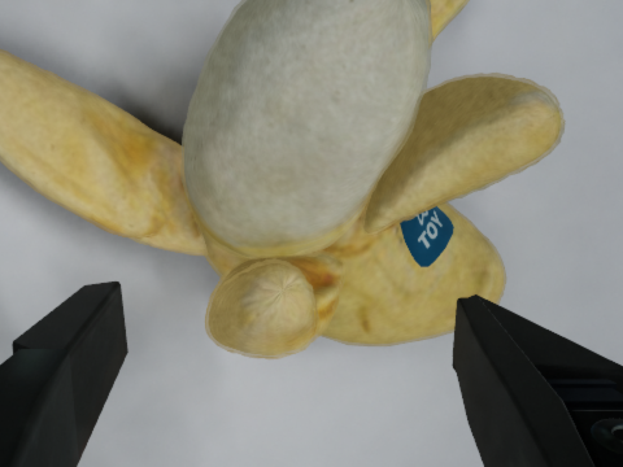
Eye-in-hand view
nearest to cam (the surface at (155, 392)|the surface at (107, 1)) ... the surface at (107, 1)
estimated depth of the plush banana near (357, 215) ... 151 mm
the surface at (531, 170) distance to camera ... 233 mm
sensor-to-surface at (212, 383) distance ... 205 mm
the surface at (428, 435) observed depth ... 246 mm
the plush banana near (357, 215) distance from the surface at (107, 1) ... 70 mm
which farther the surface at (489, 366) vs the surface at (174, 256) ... the surface at (174, 256)
